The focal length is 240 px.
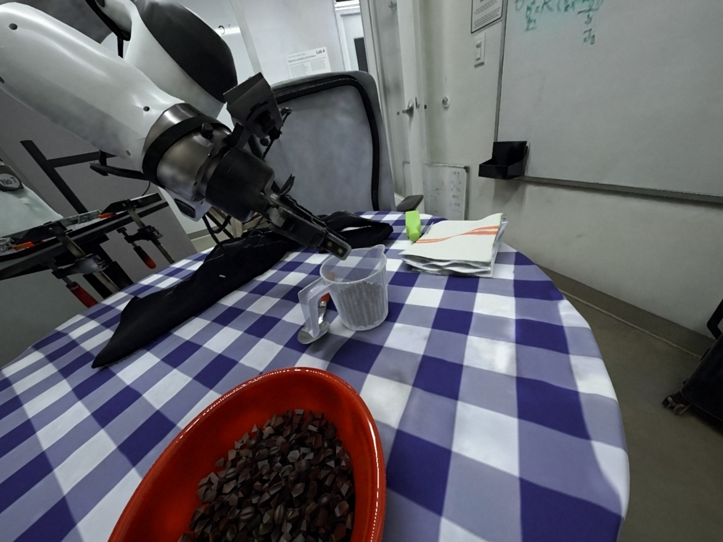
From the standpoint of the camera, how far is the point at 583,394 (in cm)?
20.2

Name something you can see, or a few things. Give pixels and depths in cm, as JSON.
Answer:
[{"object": "white towel", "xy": [445, 246], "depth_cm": 40.3}, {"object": "black cloth", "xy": [172, 313], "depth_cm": 43.0}, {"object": "clear plastic measuring cup", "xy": [361, 277], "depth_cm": 35.0}, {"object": "dark brown chunks", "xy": [305, 525], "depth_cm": 15.1}, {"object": "green toy bottle", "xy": [414, 231], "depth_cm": 48.9}]

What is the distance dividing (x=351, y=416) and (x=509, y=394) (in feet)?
0.47

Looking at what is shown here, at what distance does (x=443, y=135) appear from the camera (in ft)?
5.70

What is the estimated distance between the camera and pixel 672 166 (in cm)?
78.5

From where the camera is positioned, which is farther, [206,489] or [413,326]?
[413,326]

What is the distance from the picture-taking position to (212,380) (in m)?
0.29

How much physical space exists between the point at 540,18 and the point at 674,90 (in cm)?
58.1

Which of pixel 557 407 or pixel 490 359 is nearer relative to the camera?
pixel 557 407

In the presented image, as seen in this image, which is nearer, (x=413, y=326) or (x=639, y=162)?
(x=413, y=326)

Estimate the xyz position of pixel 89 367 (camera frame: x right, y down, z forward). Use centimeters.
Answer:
(-41.3, 14.7, 36.4)

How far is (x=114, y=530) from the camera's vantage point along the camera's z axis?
0.14 m

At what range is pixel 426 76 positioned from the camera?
67.09 inches

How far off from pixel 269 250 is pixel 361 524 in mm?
488

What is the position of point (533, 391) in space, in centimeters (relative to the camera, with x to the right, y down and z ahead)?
(15.2, 10.7, 21.2)

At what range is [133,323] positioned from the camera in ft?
1.42

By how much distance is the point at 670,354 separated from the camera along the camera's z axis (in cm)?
91.9

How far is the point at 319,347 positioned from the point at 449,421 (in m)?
0.17
